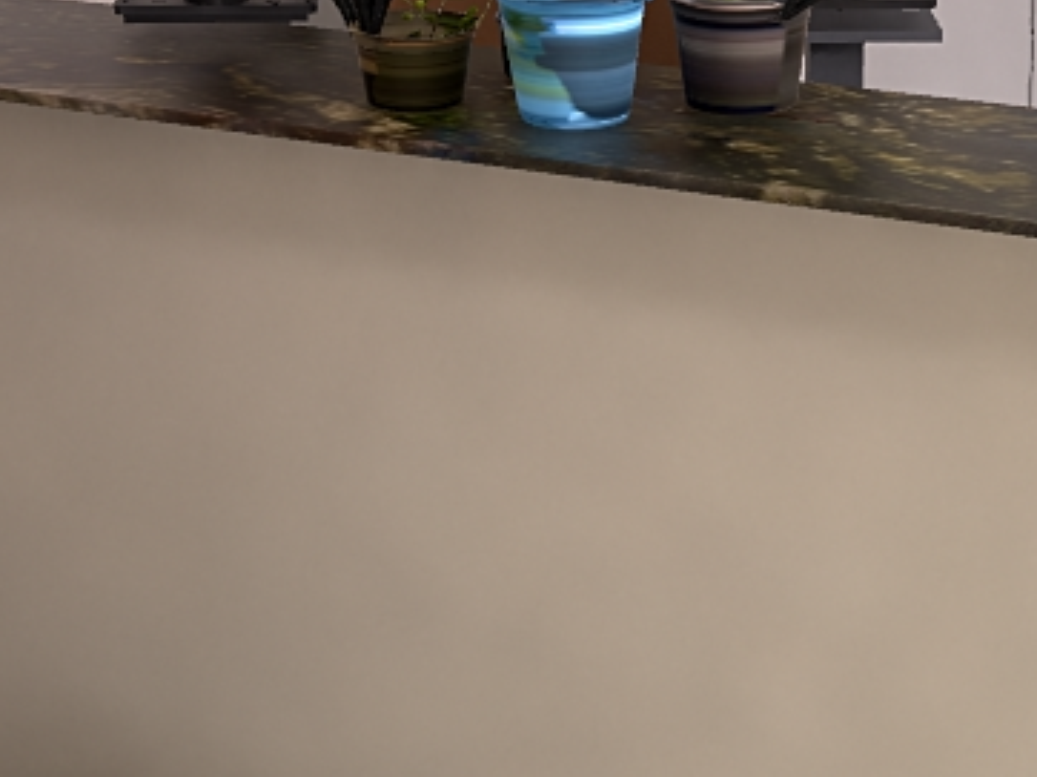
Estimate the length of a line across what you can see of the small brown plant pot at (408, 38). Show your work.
Actual span ≈ 10.1 cm
Edge pixels: (418, 0), (418, 111)
Span in the image = 111 - 0 = 111 px
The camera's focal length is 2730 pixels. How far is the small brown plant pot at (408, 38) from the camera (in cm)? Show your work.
Distance from the camera = focal length × actual span / span in the image = 2730 × 10.1 / 111 = 248.4 cm
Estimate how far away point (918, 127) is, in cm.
239.4
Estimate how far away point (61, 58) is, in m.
2.620
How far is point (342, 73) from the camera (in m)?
2.573
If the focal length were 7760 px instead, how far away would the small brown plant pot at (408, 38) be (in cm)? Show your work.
Distance from the camera = focal length × actual span / span in the image = 7760 × 10.1 / 111 = 706.1 cm
